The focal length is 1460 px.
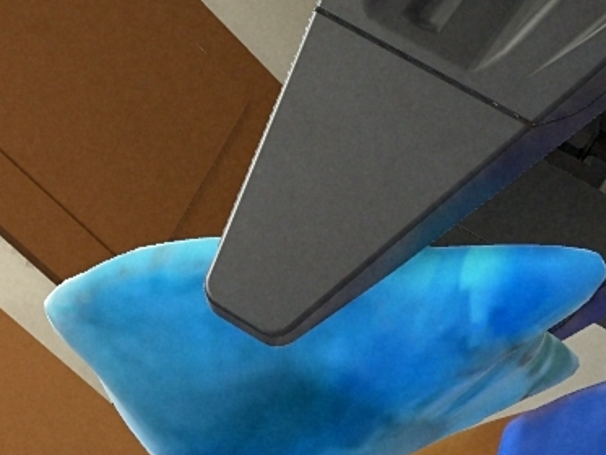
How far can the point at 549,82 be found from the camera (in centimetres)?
15.6

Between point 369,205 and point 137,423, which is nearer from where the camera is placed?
point 369,205

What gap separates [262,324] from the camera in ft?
0.51

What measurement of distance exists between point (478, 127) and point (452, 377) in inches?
1.26

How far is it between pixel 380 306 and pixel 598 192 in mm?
82

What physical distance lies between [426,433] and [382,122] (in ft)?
0.14

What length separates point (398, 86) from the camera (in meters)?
0.16

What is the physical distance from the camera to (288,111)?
0.16 metres

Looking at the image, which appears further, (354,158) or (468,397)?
(468,397)

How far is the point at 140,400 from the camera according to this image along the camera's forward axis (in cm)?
17.4

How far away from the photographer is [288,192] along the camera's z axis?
0.16 metres

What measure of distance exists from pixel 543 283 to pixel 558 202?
0.241ft

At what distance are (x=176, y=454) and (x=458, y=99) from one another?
56mm

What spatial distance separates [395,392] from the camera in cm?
17.0

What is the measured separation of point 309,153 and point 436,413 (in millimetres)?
39

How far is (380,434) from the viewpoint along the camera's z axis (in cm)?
17.5

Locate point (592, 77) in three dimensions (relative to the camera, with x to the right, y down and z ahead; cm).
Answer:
(3.1, -1.6, 15.5)

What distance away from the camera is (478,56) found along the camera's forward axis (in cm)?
15.9

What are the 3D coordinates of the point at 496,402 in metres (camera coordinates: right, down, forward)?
(0.025, 0.023, 0.188)

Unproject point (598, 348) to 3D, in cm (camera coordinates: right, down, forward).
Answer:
(40.3, 16.5, 196.3)
